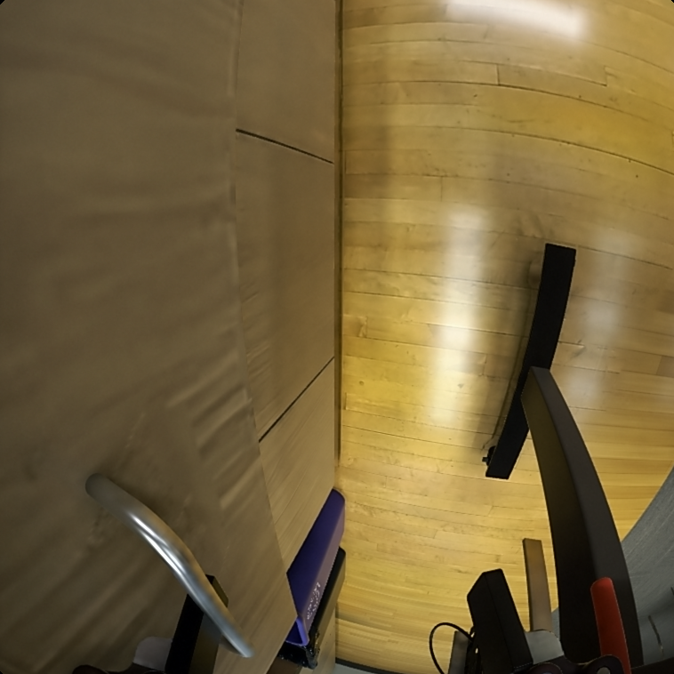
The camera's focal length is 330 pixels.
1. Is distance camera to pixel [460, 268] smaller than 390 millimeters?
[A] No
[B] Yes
[A]
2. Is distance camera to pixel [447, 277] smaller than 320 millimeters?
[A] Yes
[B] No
[B]
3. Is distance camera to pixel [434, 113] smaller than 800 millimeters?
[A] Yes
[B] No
[A]
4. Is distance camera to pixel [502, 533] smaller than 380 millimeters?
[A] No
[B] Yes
[A]
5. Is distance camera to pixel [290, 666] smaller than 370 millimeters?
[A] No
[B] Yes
[A]
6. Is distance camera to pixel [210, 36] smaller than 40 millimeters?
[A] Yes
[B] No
[B]
